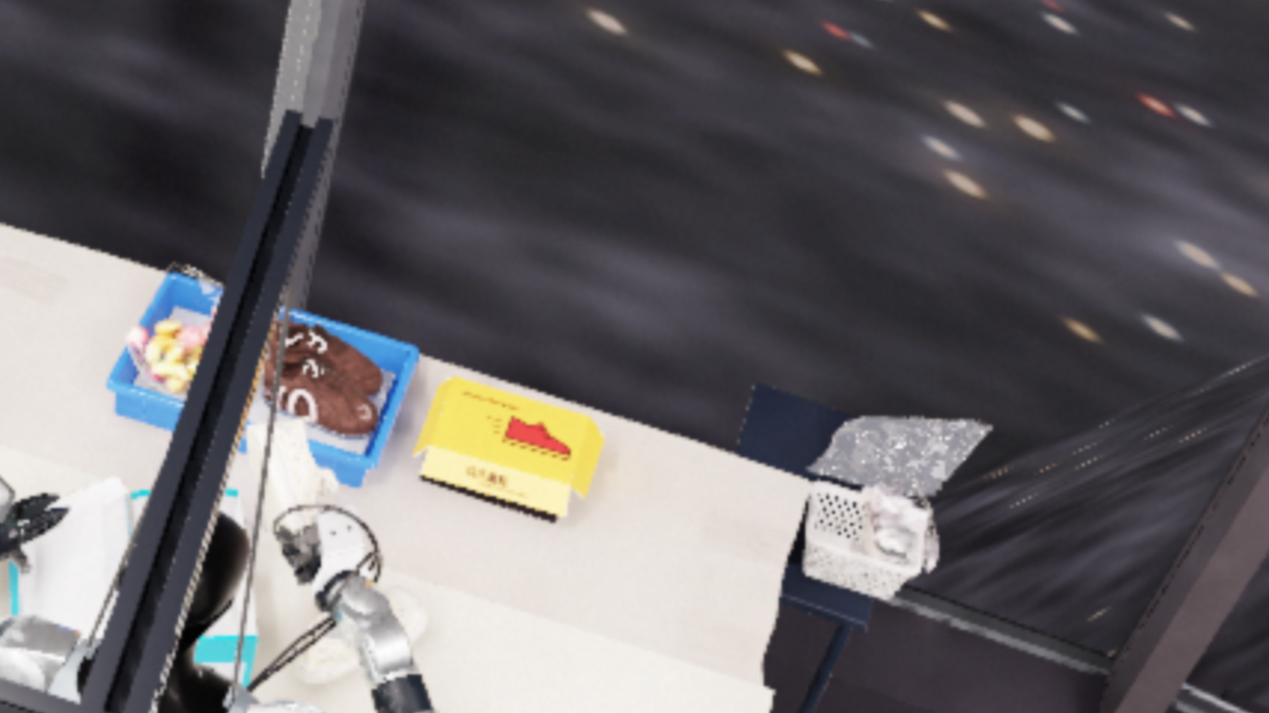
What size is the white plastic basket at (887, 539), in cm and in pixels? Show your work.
Actual span ≈ 18.7 cm
Edges: (806, 537), (936, 537)
Span in pixels = 936 − 806 = 130 px
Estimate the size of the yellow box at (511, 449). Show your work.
Actual span ≈ 23.4 cm
Edges: (425, 421), (591, 476)
Span in pixels = √((591 − 425)² + (476 − 421)²) = 175 px
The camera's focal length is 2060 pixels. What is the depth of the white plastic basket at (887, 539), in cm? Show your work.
Distance = focal length × actual span / span in pixels = 2060 × 18.7 / 130 = 296.3 cm
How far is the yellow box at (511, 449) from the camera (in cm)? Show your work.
Distance = focal length × actual span / span in pixels = 2060 × 23.4 / 175 = 275.5 cm
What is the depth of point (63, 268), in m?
2.940
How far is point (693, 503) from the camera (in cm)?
283.7
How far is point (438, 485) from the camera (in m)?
2.760
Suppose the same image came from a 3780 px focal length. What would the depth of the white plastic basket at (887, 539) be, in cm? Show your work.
Distance = focal length × actual span / span in pixels = 3780 × 18.7 / 130 = 543.7 cm
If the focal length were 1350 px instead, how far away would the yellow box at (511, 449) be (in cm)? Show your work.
Distance = focal length × actual span / span in pixels = 1350 × 23.4 / 175 = 180.5 cm
